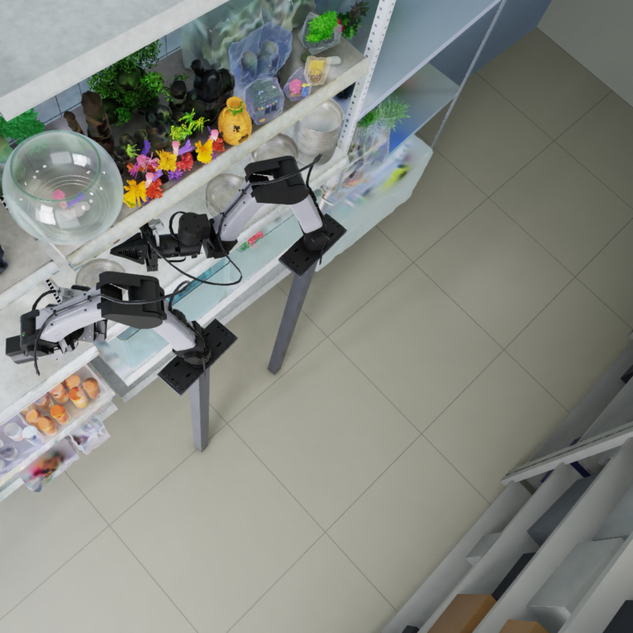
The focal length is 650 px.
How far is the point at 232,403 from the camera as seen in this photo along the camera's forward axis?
278.4 centimetres

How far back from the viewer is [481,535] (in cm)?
262.4

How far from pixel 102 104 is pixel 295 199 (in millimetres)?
451

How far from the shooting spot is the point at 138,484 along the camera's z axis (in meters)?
2.599

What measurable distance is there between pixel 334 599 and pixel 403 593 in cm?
28.4

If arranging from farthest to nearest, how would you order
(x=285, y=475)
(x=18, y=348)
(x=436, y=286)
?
1. (x=436, y=286)
2. (x=285, y=475)
3. (x=18, y=348)

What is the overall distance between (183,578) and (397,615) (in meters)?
0.825

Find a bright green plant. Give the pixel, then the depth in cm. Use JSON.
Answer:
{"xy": [321, 25], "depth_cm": 153.4}

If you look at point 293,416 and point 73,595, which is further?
point 293,416

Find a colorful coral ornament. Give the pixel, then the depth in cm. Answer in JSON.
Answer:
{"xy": [206, 153], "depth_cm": 143.7}

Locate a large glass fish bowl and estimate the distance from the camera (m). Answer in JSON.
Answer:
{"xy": [58, 151], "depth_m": 1.359}

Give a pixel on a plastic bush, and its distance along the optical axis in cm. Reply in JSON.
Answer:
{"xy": [122, 96], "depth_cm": 138.6}

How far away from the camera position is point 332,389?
2.879m

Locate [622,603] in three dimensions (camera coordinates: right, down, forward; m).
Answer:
(0.637, 0.597, 1.354)

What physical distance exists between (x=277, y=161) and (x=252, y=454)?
1567 millimetres

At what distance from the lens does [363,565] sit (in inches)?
102.91

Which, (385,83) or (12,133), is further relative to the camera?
(385,83)

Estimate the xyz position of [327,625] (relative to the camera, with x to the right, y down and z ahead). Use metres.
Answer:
(0.042, 1.189, 2.508)

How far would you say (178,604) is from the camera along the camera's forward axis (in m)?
2.456

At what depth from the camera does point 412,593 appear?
252.0 cm

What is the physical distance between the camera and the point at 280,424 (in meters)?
2.782
